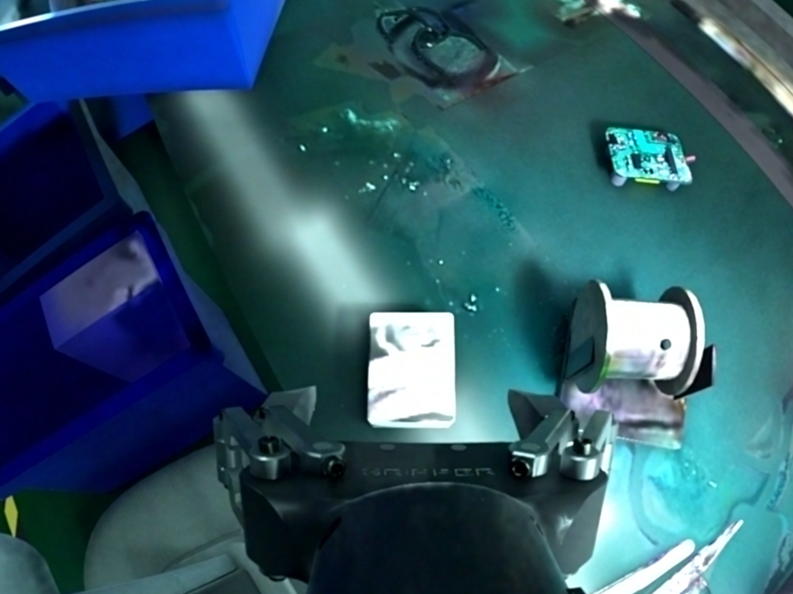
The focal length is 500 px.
With 200 millimetres more along my pointing direction, would I still be short of the small green circuit board at (668, 164)? -> no
Is the small green circuit board at (668, 164) right of the gripper or left of it? -> right
How far apart are the jaw tips and point (516, 266)? In mm, please. -> 121
Point the gripper at the small green circuit board at (668, 164): going by the camera picture, up or down? -> up
Estimate how far point (455, 274) sits to the left or right of the gripper tips. In mm, please. Positive means right. -> 30
How would the gripper need to translate, in its own coordinates, for its tips to touch point (653, 143)? In mm, please. Count right and up and forward as positive. -> 180, 143, 101
